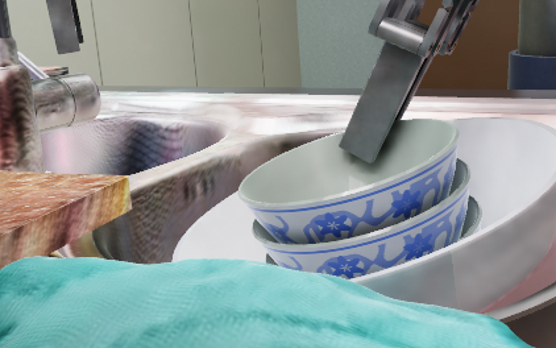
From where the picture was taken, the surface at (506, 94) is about 55 cm away.
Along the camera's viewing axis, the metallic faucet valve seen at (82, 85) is 37 cm out.
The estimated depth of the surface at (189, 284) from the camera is 16 cm.
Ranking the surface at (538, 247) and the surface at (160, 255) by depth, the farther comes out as the surface at (160, 255).
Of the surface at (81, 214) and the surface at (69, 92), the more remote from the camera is the surface at (69, 92).
